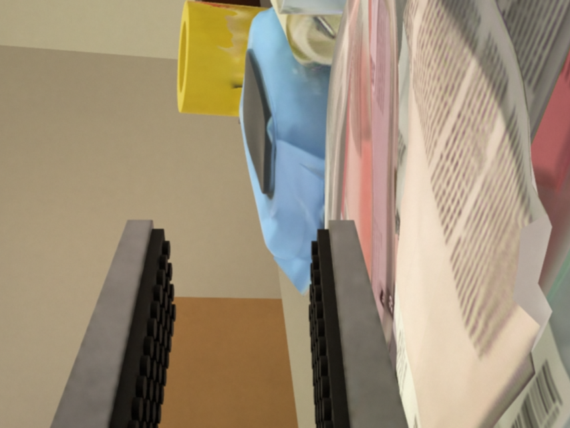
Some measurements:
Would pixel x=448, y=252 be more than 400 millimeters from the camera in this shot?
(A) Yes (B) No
(B)
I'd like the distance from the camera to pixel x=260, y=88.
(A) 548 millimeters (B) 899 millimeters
(A)
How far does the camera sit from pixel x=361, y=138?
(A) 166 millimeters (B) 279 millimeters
(B)
